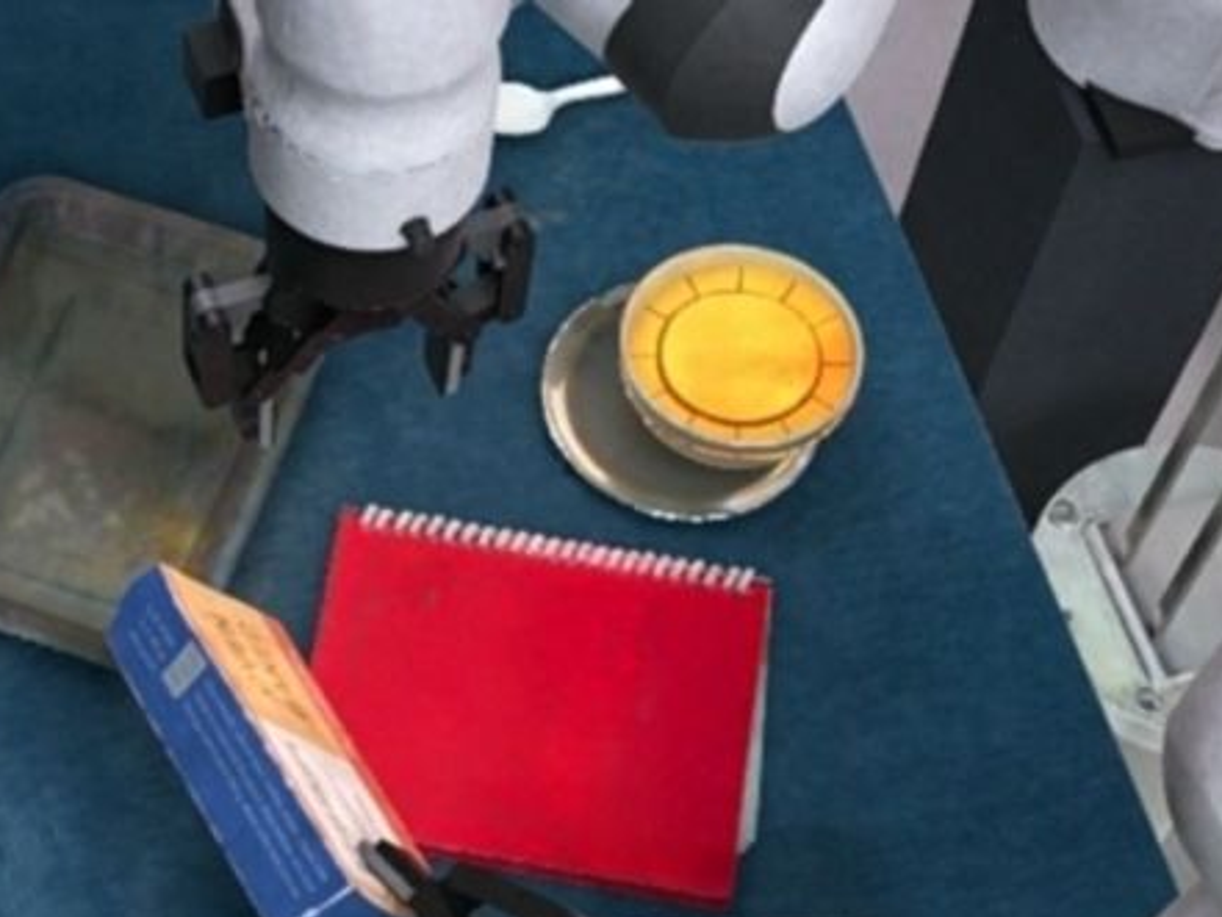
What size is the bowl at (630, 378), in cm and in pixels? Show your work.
Physical span ≈ 11.9 cm
Edges: (621, 355), (864, 355)
Apparent span = 864 − 621 = 243 px
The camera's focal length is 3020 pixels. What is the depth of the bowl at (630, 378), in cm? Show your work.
Distance from the camera = focal length × physical span / apparent span = 3020 × 11.9 / 243 = 147.9 cm
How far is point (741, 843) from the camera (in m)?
1.399
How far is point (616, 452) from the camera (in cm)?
150.0
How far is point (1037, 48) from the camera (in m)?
1.639
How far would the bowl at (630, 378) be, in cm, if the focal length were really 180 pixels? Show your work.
Distance from the camera = focal length × physical span / apparent span = 180 × 11.9 / 243 = 8.8 cm
